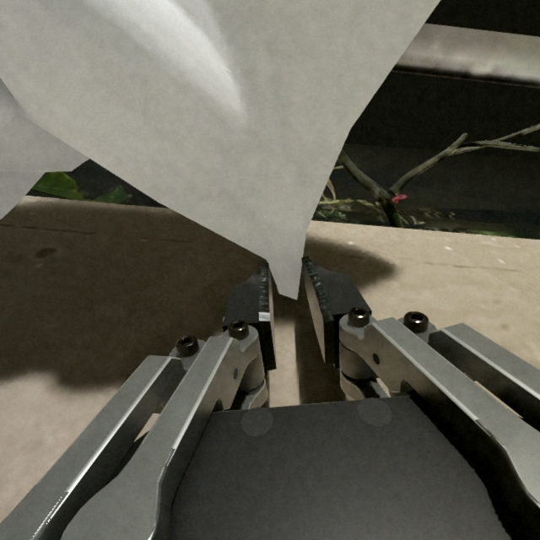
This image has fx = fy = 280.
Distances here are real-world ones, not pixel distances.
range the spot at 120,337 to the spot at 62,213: 135 millimeters
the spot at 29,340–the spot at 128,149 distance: 95 millimeters
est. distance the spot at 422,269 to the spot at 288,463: 165 millimeters
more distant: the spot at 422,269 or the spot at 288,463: The spot at 422,269
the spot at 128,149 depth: 81 millimeters
